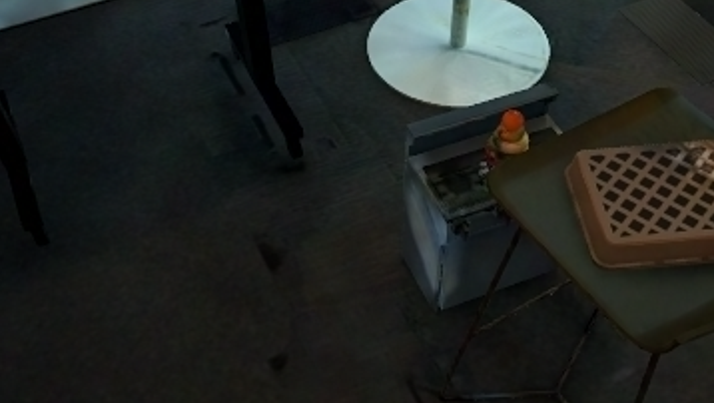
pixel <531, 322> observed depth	1.98 metres.
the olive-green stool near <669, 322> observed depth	1.12 metres.
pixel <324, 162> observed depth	2.35 metres.
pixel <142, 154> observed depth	2.39 metres.
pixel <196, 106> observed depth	2.53 metres.
